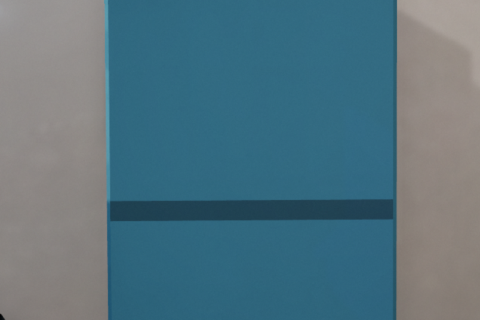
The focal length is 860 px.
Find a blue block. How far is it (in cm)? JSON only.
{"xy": [272, 206], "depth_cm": 8.2}
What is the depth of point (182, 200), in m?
0.082
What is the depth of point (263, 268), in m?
0.083
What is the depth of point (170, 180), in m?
0.082
